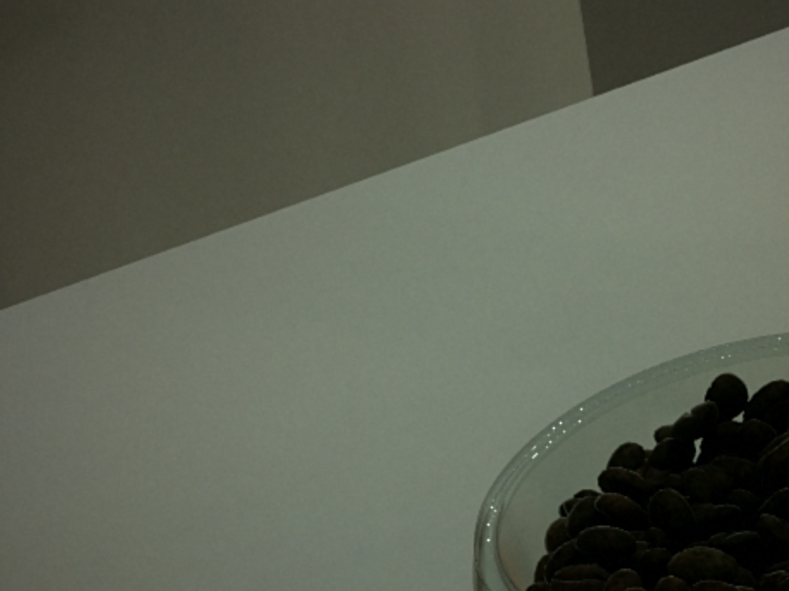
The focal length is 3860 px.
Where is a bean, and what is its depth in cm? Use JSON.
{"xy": [707, 559], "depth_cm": 60.0}
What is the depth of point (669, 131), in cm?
89.1
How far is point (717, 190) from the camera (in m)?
0.861
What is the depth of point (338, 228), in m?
0.891
